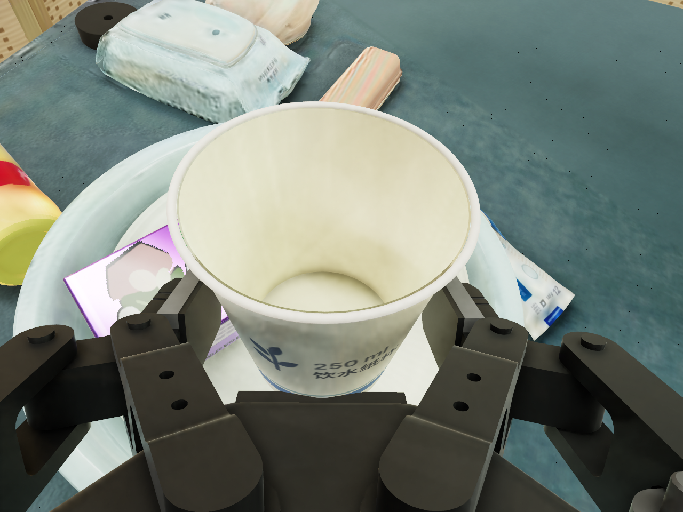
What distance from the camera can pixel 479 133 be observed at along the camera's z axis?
0.480 metres

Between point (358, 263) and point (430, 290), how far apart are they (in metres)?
0.084

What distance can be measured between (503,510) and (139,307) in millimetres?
194

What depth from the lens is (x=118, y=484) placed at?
0.067m

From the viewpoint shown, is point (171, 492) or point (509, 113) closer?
point (171, 492)

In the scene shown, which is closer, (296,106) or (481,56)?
(296,106)

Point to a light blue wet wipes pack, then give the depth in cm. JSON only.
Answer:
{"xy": [192, 72], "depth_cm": 43.0}

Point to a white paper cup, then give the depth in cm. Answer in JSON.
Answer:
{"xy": [364, 222], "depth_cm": 16.9}

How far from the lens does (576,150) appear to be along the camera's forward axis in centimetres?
47.7

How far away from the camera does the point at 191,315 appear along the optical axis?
122 millimetres

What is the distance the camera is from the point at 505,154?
46.5 centimetres

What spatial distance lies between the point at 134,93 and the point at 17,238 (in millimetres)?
221

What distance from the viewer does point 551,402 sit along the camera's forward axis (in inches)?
4.20

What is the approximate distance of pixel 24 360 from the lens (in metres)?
0.093

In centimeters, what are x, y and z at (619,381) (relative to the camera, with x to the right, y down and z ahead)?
(5.3, 2.4, 9.3)

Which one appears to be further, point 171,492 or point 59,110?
point 59,110

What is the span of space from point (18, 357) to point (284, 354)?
5.8cm

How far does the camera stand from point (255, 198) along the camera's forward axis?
0.154 meters

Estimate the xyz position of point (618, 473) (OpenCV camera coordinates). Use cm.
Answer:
(5.1, 4.0, 8.9)
